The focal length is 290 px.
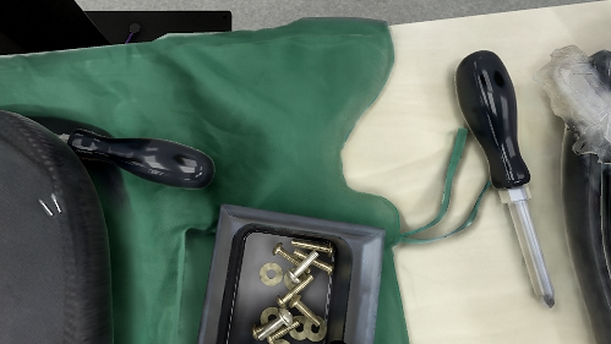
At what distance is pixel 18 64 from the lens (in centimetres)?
22.2

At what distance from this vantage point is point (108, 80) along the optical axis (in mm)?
229

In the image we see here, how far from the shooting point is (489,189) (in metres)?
0.25

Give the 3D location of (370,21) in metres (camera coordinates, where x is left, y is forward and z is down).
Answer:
(-0.051, 0.270, -0.125)

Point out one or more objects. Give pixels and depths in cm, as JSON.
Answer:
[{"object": "black screwdriver", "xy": [135, 157], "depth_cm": 18.8}, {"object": "black-handled screwdriver", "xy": [497, 126], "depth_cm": 23.6}]

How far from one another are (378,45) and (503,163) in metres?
0.13

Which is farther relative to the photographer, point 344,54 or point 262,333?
point 344,54

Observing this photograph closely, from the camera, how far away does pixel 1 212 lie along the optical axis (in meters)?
0.15

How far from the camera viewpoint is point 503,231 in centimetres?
24.3

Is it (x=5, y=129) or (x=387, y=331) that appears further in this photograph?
(x=387, y=331)

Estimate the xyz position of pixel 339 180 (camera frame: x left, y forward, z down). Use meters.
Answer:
(-0.024, 0.232, 0.009)

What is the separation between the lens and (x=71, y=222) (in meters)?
0.16

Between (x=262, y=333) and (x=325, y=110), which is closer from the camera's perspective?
(x=262, y=333)

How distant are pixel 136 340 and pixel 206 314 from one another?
0.249ft

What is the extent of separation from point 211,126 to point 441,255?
0.21 meters

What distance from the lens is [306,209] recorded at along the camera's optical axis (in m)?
0.23

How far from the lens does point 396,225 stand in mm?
224

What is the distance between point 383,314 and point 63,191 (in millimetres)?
237
